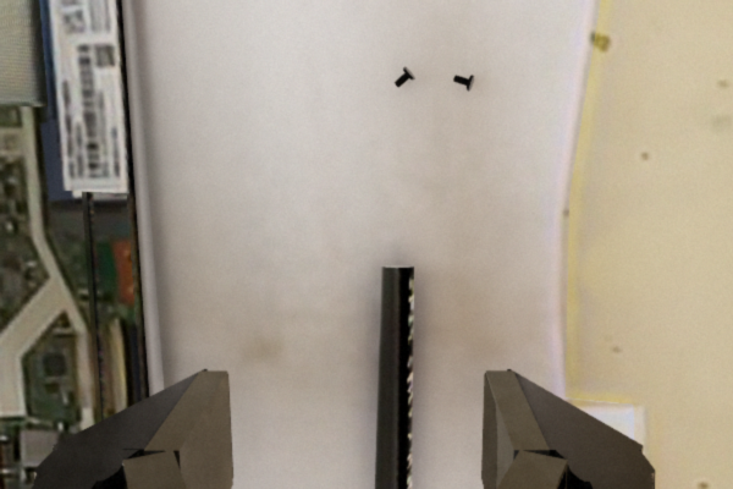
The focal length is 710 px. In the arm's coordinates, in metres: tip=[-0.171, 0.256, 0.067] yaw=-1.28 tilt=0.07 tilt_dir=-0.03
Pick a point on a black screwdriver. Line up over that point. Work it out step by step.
Black screwdriver: pixel (397, 454)
Spot straight below the gripper: (361, 363)
Offset right in the picture ≈ 0.010 m
Offset up in the picture ≈ -0.023 m
Picture right, in the arm's axes = (cos(yaw), sin(yaw)) = (cos(-1.28), sin(-1.28)) = (0.287, -0.958)
Picture up, in the arm's axes = (-sin(yaw), cos(yaw)) = (0.958, 0.287)
Move = offset right × picture right + offset up × picture up = 0.010 × (0.287, -0.958) + (-0.023) × (0.958, 0.287) = (-0.019, -0.016) m
Target = tip + move = (-0.171, 0.256) + (-0.019, -0.016) = (-0.190, 0.240) m
Distance to move = √((-0.019)² + (-0.016)²) = 0.025 m
Lined up before the move (within 0.02 m)? 0.025 ≥ 0.02, so no
